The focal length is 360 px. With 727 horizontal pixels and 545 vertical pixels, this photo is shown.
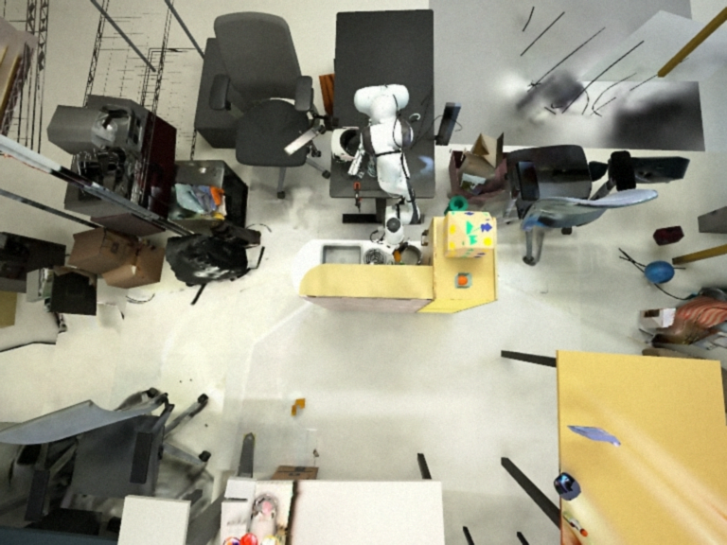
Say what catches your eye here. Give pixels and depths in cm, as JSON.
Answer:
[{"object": "backpack", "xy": [216, 262], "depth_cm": 242.3}, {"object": "packing carton", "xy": [485, 155], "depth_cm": 217.8}, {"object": "desk chair", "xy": [115, 454], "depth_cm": 205.6}]

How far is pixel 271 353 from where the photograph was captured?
8.546 ft

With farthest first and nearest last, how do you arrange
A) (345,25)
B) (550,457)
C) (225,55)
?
1. (550,457)
2. (345,25)
3. (225,55)

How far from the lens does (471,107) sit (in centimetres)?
284.3

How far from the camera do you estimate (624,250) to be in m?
2.589

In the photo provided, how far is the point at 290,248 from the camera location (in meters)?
2.730

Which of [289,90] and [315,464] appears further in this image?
[315,464]

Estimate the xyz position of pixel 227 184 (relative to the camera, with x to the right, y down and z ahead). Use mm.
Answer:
(-990, -638, 2604)

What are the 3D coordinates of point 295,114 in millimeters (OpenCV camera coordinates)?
(-454, -1058, 2397)

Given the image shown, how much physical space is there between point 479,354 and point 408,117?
164.3cm

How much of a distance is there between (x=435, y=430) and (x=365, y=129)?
2004 mm

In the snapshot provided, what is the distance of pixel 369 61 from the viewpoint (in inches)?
85.28

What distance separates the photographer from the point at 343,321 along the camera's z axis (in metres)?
2.615

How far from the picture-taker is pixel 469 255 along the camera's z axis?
1590 millimetres

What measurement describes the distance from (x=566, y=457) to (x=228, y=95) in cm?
301.2

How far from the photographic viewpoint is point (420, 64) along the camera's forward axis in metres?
2.143

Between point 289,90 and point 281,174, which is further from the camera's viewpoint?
point 281,174

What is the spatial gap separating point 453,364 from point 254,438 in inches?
58.78
